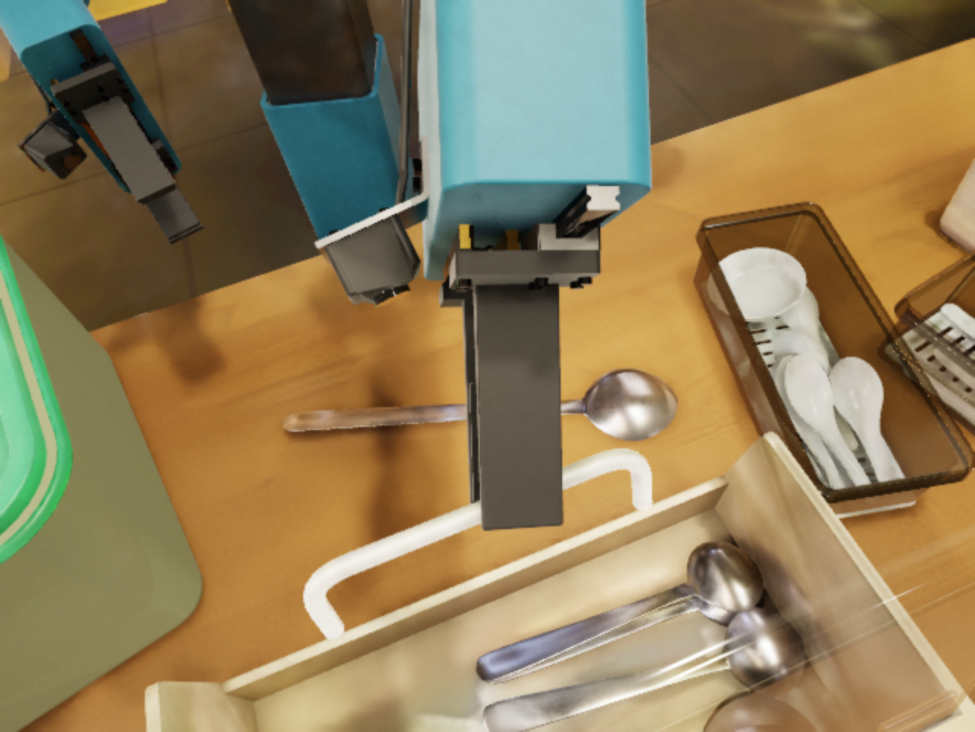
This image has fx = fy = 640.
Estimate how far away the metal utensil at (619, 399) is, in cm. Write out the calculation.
True size: about 7.3 cm
Edges: (589, 386), (671, 422)
Size in the image = sqrt((671 - 589)^2 + (422 - 386)^2) = 90 px
Depth = focal length * true size / size in the image = 640 * 7.3 / 90 = 51.9 cm
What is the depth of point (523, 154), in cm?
13.0
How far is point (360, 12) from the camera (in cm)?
72.6
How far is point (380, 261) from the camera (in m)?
0.19
